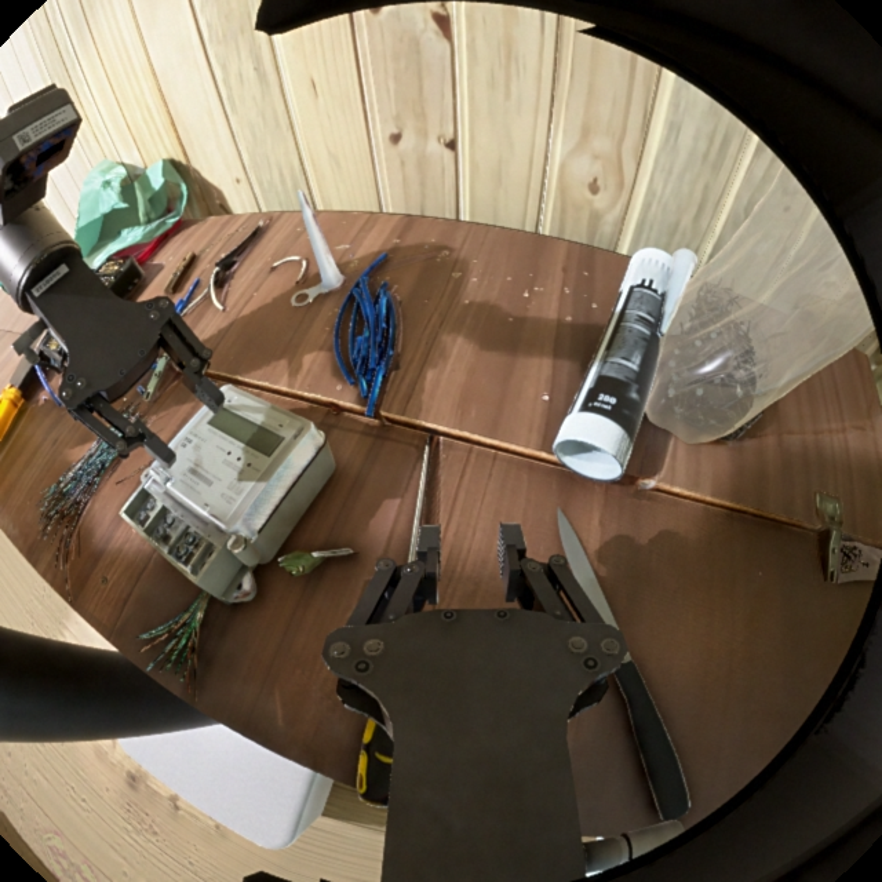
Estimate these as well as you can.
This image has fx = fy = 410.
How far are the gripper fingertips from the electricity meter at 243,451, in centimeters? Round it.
16

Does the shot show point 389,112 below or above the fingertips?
above

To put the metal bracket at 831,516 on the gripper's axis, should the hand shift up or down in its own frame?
down

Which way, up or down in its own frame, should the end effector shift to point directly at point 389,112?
up

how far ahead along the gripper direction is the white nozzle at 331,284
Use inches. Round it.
10

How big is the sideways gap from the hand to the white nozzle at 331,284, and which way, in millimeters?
124 left

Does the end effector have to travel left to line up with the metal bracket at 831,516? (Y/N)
N

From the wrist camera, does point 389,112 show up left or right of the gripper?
left

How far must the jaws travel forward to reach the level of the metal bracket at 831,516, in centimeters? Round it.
6

